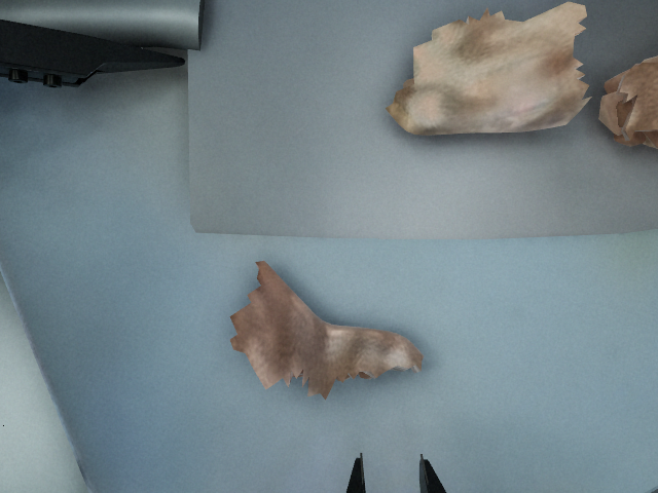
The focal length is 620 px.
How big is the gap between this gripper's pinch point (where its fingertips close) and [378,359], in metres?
0.051

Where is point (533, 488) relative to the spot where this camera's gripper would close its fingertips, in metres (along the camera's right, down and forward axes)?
(0.053, 0.030, 0.059)

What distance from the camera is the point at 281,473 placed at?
0.205m

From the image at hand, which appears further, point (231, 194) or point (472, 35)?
point (231, 194)

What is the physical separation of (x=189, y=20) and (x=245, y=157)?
50mm

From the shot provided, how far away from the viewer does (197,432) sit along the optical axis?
208mm

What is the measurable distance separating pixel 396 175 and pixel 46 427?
5.94 inches

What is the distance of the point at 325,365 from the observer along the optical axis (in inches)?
7.28

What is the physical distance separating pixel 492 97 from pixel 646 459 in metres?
0.130

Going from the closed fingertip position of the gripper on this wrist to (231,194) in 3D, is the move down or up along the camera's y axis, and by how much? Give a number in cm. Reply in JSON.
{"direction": "up", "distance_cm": 6.7}

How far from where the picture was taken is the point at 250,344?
18.1 centimetres

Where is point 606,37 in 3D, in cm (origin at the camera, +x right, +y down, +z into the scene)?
(9.7, -7.3, 21.8)

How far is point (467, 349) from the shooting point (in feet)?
0.696

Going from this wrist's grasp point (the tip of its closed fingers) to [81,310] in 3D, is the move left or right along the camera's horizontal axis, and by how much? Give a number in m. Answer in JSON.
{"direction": "left", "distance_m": 0.099}

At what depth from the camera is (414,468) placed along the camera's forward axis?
0.205 m

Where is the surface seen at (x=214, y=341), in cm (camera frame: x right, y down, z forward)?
(-3.9, 3.2, 21.3)

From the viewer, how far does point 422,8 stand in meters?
0.218

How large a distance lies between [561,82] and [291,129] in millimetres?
90

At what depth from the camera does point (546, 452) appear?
0.206 meters

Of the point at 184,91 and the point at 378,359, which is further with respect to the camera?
the point at 184,91

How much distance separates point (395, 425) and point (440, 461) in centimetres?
1.9

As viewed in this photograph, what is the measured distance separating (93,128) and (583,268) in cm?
18.2

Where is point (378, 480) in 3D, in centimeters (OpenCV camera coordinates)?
(1.6, 7.7, 20.5)

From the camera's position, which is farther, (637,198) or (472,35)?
(637,198)

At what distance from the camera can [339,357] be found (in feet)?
0.628
